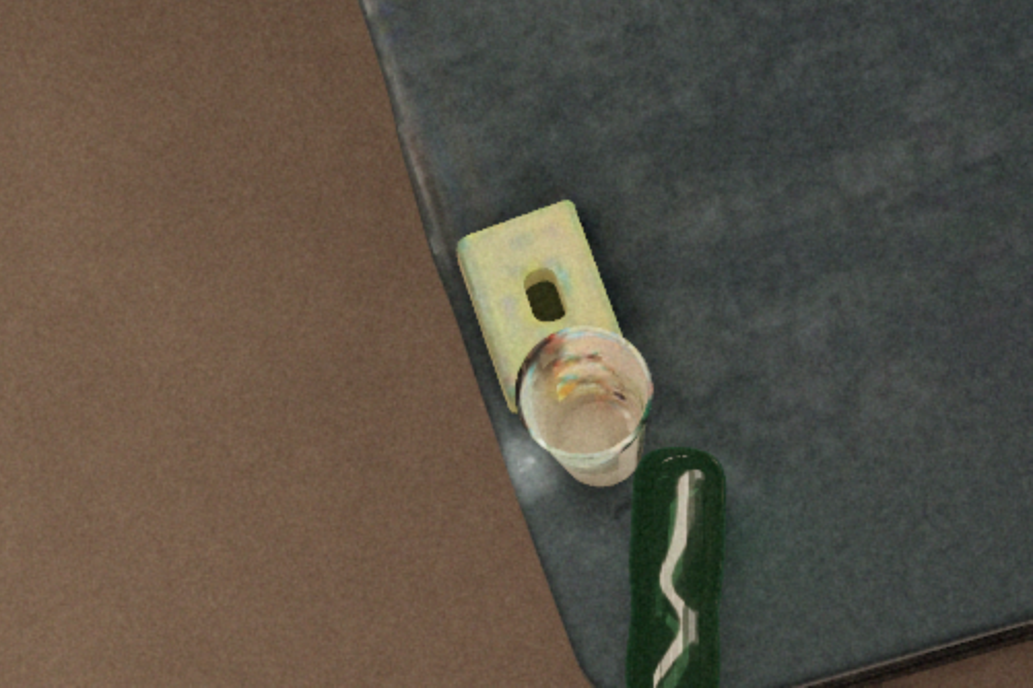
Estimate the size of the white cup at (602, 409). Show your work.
Physical size ≈ 9.7 cm
Opposite edges: (534, 346), (643, 448)
Size in pixels = √((643 - 534)² + (448 - 346)²) = 149 px
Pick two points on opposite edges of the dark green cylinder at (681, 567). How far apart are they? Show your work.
Physical size ≈ 5.8 cm
Opposite edges: (628, 566), (723, 569)
Size in pixels = √((723 - 628)² + (569 - 566)²) = 95 px
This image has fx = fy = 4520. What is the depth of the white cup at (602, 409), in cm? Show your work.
Distance from the camera = focal length × physical size / size in pixels = 4520 × 9.7 / 149 = 294.3 cm
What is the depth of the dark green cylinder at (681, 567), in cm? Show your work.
Distance from the camera = focal length × physical size / size in pixels = 4520 × 5.8 / 95 = 276.0 cm
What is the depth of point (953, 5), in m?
2.93
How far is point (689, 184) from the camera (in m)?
2.90
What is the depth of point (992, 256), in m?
2.87
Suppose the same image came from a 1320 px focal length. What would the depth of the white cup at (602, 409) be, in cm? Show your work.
Distance from the camera = focal length × physical size / size in pixels = 1320 × 9.7 / 149 = 85.9 cm
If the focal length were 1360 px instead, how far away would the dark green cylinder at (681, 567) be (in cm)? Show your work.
Distance from the camera = focal length × physical size / size in pixels = 1360 × 5.8 / 95 = 83.0 cm
